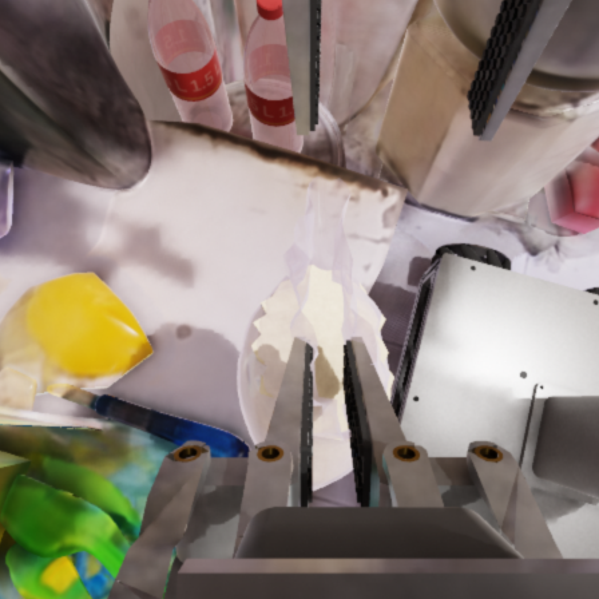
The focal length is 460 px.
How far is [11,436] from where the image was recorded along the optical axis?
1.300 feet

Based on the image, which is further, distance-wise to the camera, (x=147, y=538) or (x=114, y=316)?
(x=114, y=316)

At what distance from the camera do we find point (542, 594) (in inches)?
1.05

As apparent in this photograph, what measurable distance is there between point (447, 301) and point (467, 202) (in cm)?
37.4

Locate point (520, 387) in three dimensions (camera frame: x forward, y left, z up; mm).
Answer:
(786, -391, -155)

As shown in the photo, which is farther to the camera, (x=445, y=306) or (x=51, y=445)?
(x=445, y=306)

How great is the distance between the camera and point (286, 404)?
0.130 m

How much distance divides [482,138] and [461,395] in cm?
70.1

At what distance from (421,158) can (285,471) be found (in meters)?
1.041

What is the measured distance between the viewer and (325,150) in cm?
83.9

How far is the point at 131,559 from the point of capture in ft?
0.247

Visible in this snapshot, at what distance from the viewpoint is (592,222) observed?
1048mm

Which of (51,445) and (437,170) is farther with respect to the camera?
(437,170)

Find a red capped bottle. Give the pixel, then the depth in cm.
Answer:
[193, 96], 71.2 cm

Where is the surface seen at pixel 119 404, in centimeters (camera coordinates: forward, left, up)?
(39.7, 15.5, -9.1)

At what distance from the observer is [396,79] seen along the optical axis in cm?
92.9

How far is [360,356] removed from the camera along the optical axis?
16.2 centimetres

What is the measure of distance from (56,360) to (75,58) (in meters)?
0.273
